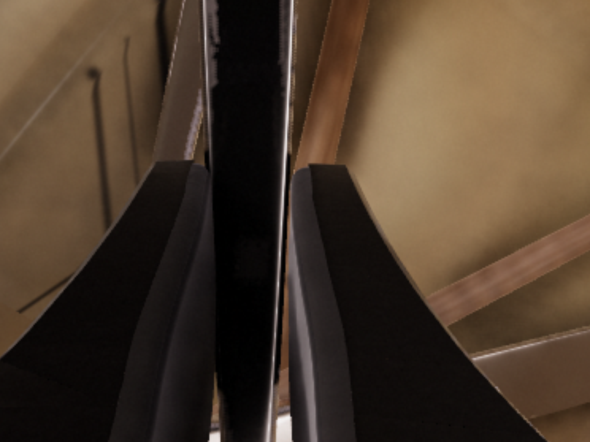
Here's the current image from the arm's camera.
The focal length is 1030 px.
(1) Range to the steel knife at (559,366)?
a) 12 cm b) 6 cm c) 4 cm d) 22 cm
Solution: d
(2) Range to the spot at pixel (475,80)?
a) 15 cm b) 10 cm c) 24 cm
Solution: c
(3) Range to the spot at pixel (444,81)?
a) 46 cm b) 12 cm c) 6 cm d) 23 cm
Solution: d
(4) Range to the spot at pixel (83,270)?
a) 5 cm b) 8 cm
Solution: b
